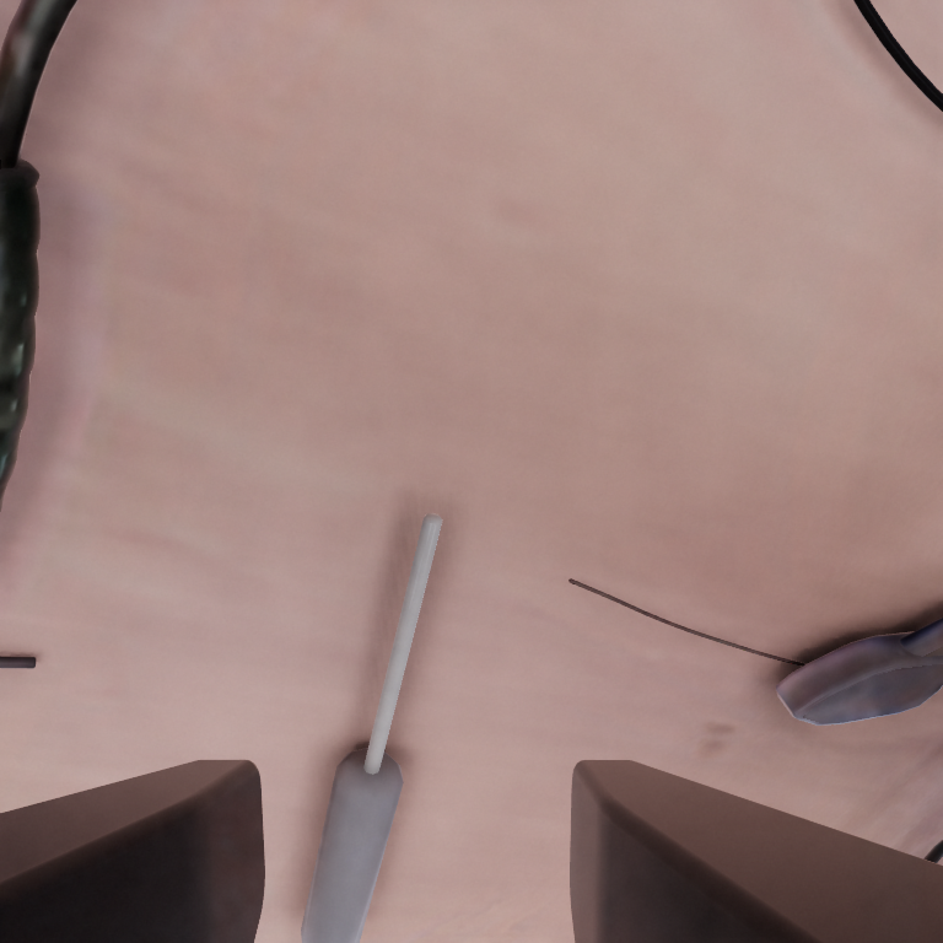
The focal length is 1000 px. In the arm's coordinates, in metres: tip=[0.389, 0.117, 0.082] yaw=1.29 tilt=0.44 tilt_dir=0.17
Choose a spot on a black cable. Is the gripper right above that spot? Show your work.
Black cable: at (914, 75)
Going straight down, the gripper lands at: (298, 192)
Gap right in the image: about 0.108 m
Gap up in the image: about 0.016 m
Image right, in the arm's axes = (cos(yaw), sin(yaw)) = (cos(1.29), sin(1.29)) = (0.277, 0.961)
Image up, in the arm's axes = (-sin(yaw), cos(yaw)) = (-0.961, 0.277)
Move = gap right * image right + gap up * image up = 0.108 * (0.277, 0.961) + 0.016 * (-0.961, 0.277) = (0.015, 0.108) m
Target = tip + move = (0.389, 0.117) + (0.015, 0.108) = (0.404, 0.225) m
Distance to move = sqrt(0.015^2 + 0.108^2) = 0.109 m
Lined up (within 0.02 m)? 0.109 >= 0.02, so no
